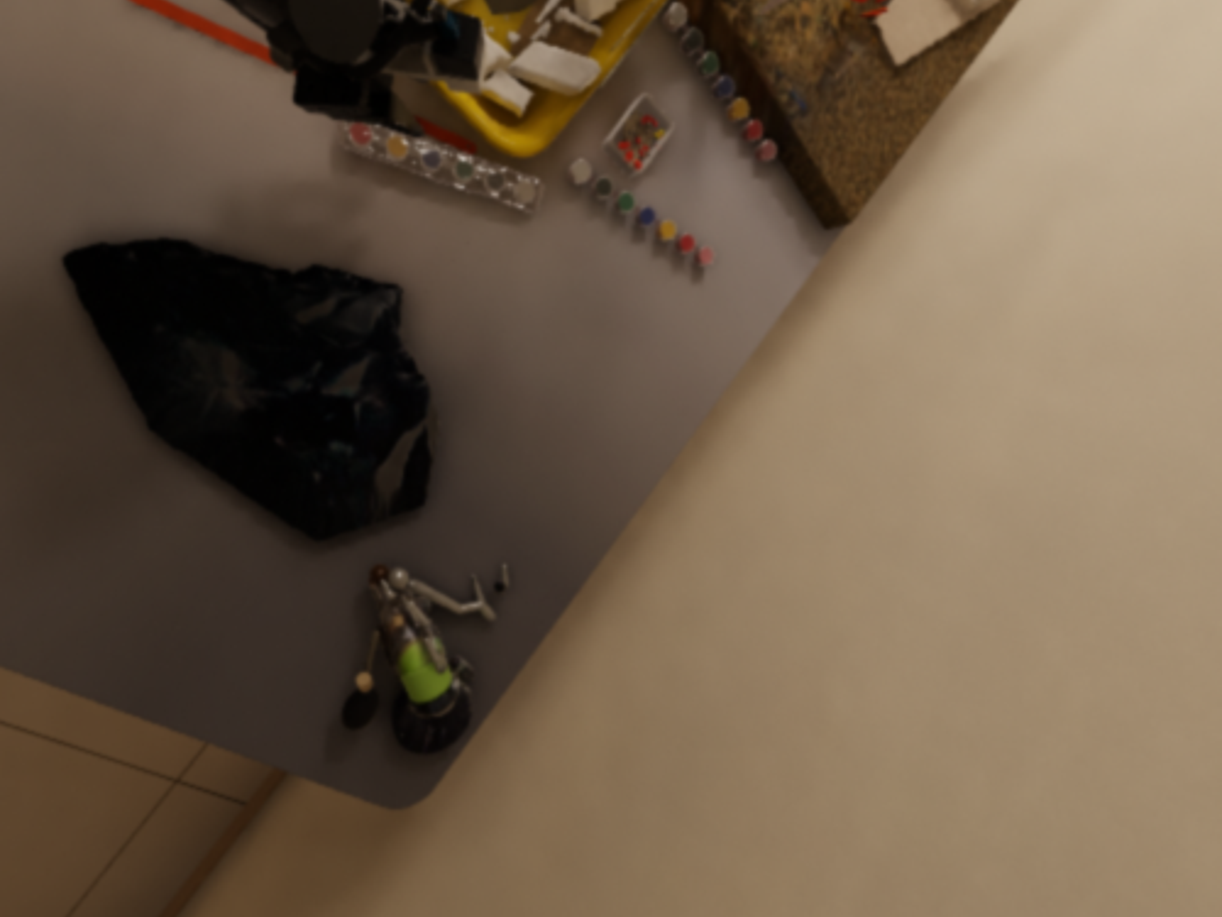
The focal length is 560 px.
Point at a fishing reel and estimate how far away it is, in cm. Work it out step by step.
Location: (424, 712)
Opposite edges: (402, 745), (433, 589)
Size in pixels = sqrt((433 - 402)^2 + (745 - 589)^2) = 159 px
Real size: about 18.7 cm
Distance from the camera = focal length * real size / size in pixels = 560 * 18.7 / 159 = 65.9 cm
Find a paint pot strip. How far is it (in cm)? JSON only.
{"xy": [736, 108], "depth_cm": 69.6}
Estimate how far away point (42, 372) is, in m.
0.485
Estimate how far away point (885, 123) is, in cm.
76.1
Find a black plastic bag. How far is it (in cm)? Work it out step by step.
Location: (314, 341)
Opposite edges: (225, 481), (265, 264)
Size in pixels = sqrt((265 - 225)^2 + (481 - 264)^2) = 221 px
Real size: about 21.2 cm
Distance from the camera = focal length * real size / size in pixels = 560 * 21.2 / 221 = 53.7 cm
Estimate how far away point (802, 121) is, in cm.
70.5
